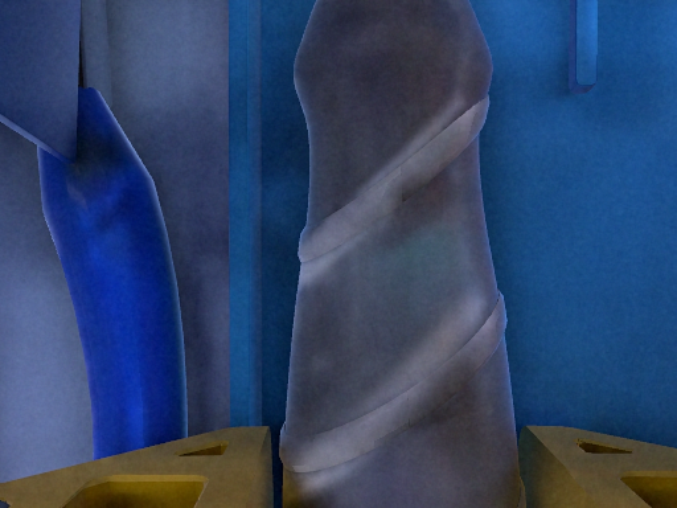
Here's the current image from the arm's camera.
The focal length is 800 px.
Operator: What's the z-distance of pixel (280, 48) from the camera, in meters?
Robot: 0.102 m.
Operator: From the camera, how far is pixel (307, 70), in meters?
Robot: 0.080 m.
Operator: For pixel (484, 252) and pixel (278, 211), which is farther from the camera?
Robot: Pixel (278, 211).
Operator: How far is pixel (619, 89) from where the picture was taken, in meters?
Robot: 0.097 m.
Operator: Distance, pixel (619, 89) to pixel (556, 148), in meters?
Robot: 0.010 m.
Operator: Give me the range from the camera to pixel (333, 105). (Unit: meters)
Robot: 0.079 m.
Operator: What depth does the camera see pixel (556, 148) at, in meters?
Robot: 0.098 m.
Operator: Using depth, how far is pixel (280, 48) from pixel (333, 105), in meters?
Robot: 0.027 m.
